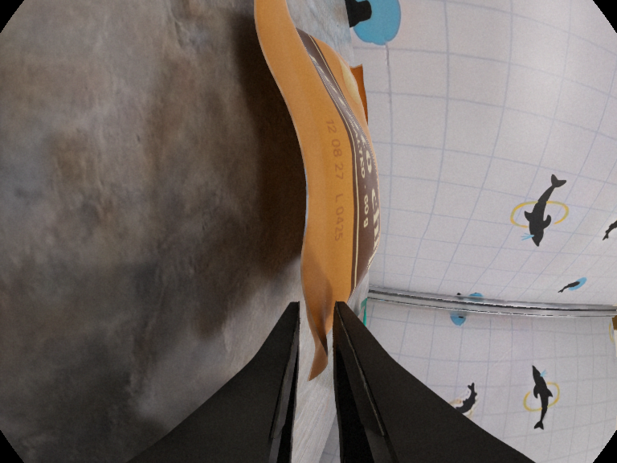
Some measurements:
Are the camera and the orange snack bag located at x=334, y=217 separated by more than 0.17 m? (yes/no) No.
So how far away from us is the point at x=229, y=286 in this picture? 0.086 m.
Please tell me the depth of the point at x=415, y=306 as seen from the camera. 0.625 m.
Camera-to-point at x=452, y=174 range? 0.337 m.
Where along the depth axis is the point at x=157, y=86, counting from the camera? 0.046 m.
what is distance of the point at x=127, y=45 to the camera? 0.035 m.
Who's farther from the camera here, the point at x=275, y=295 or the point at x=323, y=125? The point at x=275, y=295.
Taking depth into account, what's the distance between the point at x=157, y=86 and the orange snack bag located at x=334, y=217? 0.062 m.
